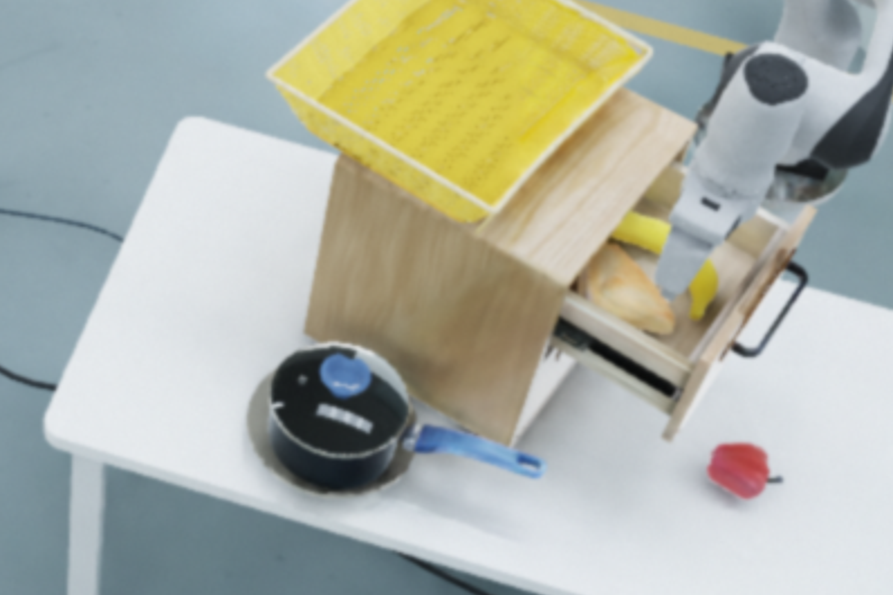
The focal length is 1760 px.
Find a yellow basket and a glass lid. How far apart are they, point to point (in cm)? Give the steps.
Yellow basket: pixel (564, 79), depth ≈ 218.4 cm
Glass lid: pixel (321, 398), depth ≈ 213.6 cm
Difference across the image ≈ 49.6 cm
Depth difference = 218.4 - 213.6 = 4.8 cm
Straight-line distance = √(difference across the image² + depth difference²) = √(49.6² + 4.8²) = 49.8 cm
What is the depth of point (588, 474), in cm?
224.0
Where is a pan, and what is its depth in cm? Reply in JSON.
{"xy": [443, 438], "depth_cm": 213.2}
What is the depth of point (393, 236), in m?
2.108
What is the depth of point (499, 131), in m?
2.118
